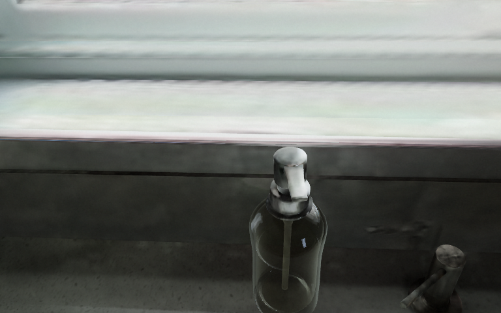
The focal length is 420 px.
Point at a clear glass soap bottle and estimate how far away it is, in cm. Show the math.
Location: (292, 283)
Opposite edges: (249, 229), (327, 229)
Span in pixels = 327 - 249 = 78 px
Real span ≈ 6.7 cm
Depth = focal length · real span / span in pixels = 420 · 6.7 / 78 = 36.1 cm
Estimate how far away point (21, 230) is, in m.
0.507
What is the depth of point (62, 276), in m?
0.467
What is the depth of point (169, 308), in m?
0.432
